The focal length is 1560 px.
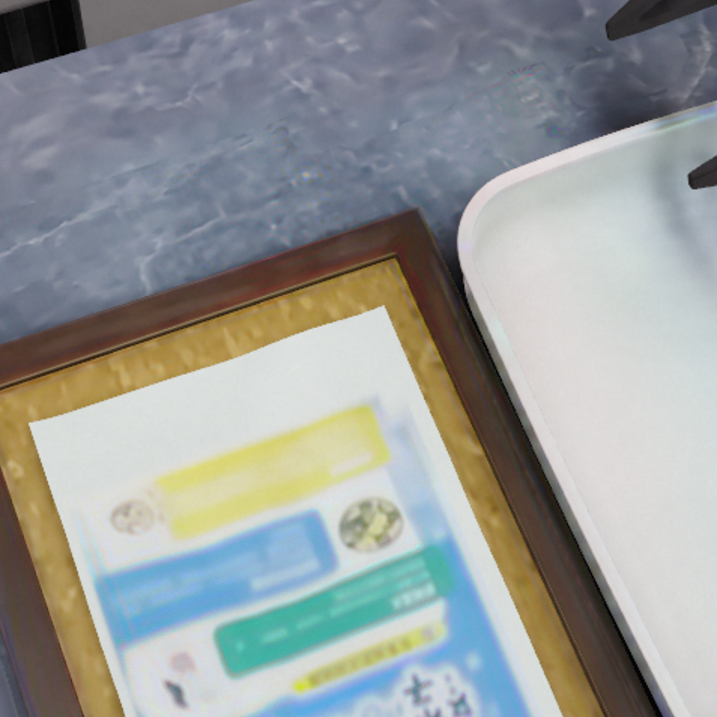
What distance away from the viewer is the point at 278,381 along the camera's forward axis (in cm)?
87.8

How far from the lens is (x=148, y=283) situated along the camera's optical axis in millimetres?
915

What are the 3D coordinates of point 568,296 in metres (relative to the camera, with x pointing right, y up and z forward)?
(0.125, 0.037, 0.922)

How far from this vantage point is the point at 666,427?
0.896 metres

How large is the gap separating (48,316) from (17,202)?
76mm

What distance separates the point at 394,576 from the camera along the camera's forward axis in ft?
2.769

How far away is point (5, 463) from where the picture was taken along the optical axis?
854 millimetres

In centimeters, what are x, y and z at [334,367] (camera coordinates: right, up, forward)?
(-1.4, -0.5, 88.4)

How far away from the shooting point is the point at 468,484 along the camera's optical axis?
867mm

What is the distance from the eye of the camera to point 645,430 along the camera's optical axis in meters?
0.894

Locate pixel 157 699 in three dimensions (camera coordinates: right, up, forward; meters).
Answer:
(-0.102, -0.174, 0.809)

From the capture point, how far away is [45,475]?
2.799 feet

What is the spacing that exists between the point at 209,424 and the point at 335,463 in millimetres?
73

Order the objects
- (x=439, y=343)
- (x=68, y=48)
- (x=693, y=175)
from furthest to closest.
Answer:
(x=68, y=48) → (x=439, y=343) → (x=693, y=175)

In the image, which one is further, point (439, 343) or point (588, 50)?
point (588, 50)

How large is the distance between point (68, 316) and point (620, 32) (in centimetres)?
37.0

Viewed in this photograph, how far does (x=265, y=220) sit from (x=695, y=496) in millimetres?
299

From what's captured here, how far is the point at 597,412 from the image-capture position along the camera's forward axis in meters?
0.896

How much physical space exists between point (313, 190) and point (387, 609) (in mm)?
262

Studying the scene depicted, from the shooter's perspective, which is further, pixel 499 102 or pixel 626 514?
pixel 499 102

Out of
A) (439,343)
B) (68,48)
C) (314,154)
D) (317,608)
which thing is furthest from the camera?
(68,48)

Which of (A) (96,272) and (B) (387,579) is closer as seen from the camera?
(B) (387,579)

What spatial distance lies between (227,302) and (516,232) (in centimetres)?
17.6
